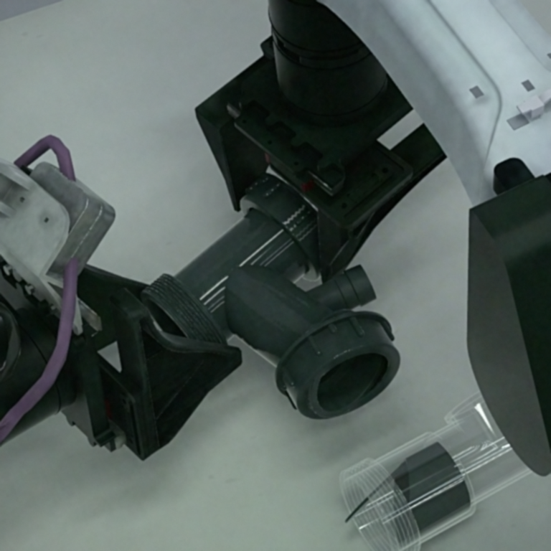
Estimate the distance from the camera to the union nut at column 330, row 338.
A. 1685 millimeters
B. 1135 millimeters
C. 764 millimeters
C.

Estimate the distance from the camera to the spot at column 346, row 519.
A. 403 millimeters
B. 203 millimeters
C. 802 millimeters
C.

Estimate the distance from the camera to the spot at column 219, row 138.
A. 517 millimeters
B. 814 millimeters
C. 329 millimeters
B.

